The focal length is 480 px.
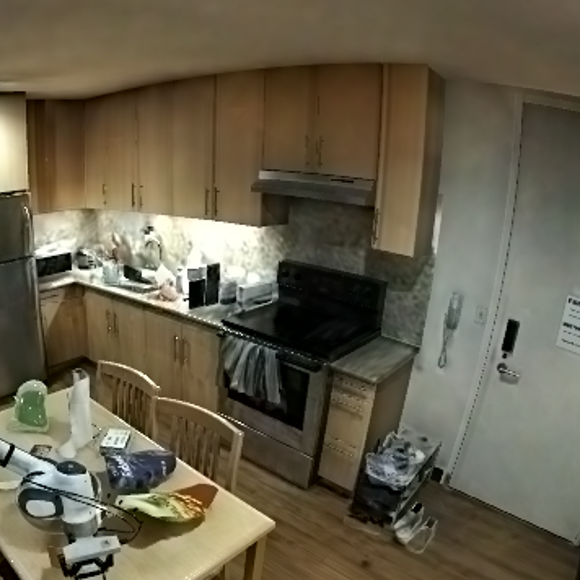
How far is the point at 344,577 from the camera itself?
6.735 feet

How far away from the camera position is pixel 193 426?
1.874 meters

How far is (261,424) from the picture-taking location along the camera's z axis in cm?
280.6

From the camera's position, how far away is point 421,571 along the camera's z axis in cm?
213.1

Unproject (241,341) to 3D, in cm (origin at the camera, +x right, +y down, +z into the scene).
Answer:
(-27.3, 29.1, 270.3)

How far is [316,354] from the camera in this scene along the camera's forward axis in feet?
8.251

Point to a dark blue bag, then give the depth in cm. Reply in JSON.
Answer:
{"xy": [150, 470], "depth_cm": 149.7}

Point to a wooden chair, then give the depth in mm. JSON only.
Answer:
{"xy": [137, 378], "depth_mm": 2112}

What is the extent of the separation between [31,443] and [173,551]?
83.3cm

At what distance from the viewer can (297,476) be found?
8.872ft

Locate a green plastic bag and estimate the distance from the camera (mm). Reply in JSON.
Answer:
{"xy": [33, 403], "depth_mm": 1742}

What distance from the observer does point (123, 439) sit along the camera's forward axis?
1685mm

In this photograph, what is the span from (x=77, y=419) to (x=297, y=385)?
127.9 centimetres

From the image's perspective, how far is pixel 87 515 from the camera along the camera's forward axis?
0.923m

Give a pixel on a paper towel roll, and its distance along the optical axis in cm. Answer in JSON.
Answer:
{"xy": [85, 432], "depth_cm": 166.5}

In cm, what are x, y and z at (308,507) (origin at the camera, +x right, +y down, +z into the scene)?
(13.8, 123.4, 256.0)
